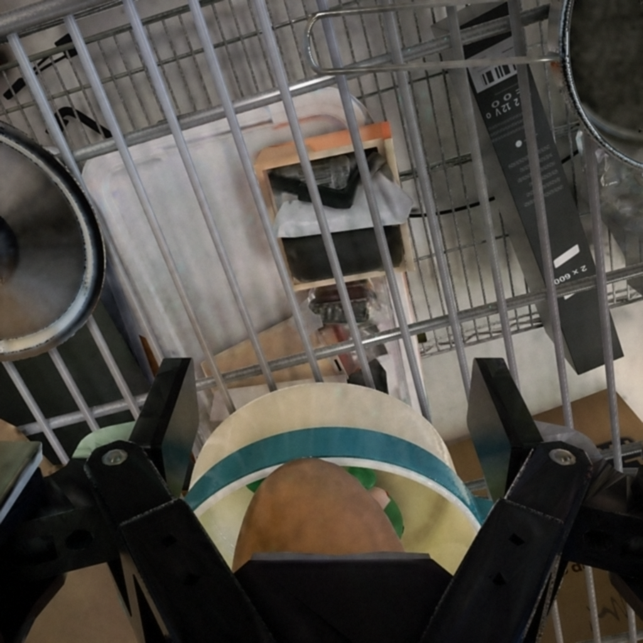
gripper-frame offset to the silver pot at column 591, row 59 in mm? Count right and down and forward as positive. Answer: [+88, -74, +80]
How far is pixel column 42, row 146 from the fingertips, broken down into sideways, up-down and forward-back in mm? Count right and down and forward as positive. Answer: [-98, -47, +69]
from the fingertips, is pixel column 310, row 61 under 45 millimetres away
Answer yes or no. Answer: no
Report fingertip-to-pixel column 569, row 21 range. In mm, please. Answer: 122
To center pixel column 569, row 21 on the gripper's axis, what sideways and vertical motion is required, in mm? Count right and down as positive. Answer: [+69, -87]
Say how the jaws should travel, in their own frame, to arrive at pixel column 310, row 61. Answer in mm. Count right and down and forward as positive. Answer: [-6, -76, +51]
